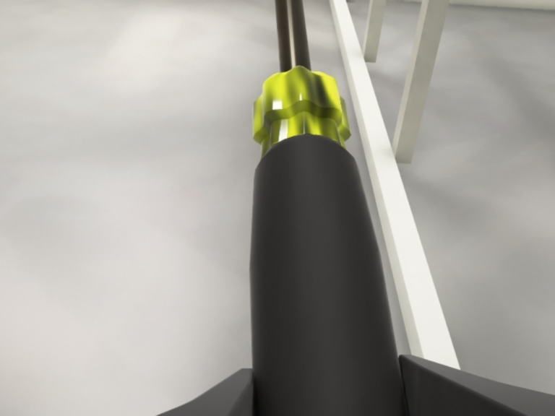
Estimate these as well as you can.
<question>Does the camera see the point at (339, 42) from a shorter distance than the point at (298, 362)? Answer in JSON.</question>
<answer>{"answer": false}</answer>
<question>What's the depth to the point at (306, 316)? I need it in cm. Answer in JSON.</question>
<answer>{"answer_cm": 10.2}</answer>
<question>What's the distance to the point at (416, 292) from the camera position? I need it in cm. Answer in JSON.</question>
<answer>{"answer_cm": 20.6}</answer>
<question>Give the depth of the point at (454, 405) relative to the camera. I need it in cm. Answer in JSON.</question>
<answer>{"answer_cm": 7.9}</answer>
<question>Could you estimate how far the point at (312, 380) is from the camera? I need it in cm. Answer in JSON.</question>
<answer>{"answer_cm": 9.5}</answer>
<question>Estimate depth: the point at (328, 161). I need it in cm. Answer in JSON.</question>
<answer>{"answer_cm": 12.7}</answer>
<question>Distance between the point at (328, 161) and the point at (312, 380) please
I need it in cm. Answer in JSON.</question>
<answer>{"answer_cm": 5.1}</answer>
